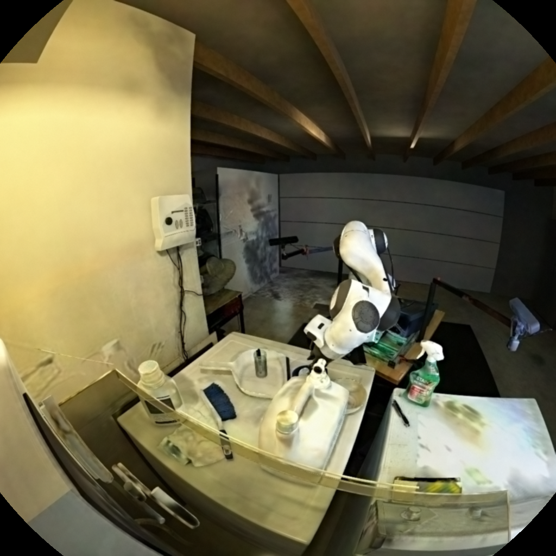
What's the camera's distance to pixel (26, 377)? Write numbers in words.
Three hundred eighty millimetres

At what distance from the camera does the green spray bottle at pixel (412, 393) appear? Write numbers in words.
Seven hundred twenty millimetres

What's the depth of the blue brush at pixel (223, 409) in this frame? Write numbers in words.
Six hundred fifty-two millimetres

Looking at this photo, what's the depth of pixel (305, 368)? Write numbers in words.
Eight hundred sixteen millimetres

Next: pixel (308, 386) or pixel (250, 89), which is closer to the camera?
Pixel (308, 386)

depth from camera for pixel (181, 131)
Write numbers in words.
Eight hundred twenty-two millimetres

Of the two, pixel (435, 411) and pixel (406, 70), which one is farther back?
Pixel (406, 70)

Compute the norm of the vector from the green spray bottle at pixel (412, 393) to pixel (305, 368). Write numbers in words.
Four hundred nineteen millimetres

